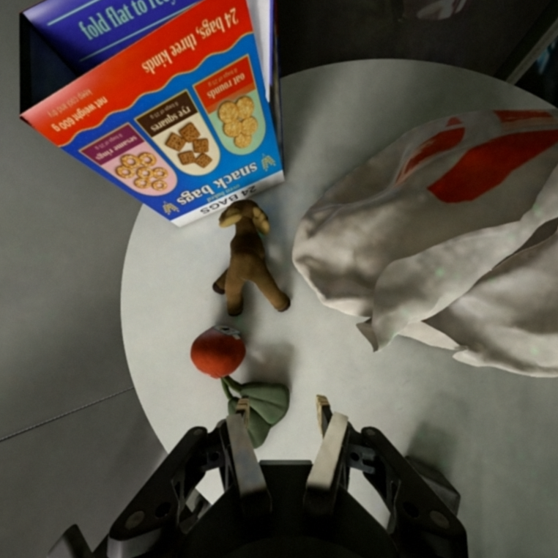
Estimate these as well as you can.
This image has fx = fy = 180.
Q1. does the camera sit more than 0.2 m from the brown plush toy near column 252, row 220
Write 1 for yes and 0 for no.
A1. 1

Q2. How much extra distance from the camera does the spot at pixel column 110, row 183 have compared with the spot at pixel column 99, row 125? (Unit: m) Reply in plain English.
A2. It's 0.339 m farther away.

Q3. Is the radish plush toy near column 220, row 358 in excess of 0.1 m from the lens? Write 1 for yes and 0 for no.
A3. 1

